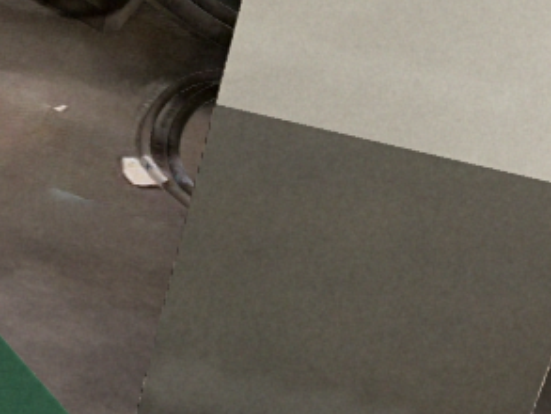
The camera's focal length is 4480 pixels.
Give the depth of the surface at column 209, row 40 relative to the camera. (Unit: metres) 4.17 m
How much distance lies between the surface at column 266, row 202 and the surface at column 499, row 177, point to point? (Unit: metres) 0.19 m
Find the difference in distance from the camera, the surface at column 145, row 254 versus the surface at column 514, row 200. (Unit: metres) 0.66 m
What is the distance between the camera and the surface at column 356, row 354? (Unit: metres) 3.50 m
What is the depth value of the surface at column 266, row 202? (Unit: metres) 3.38 m
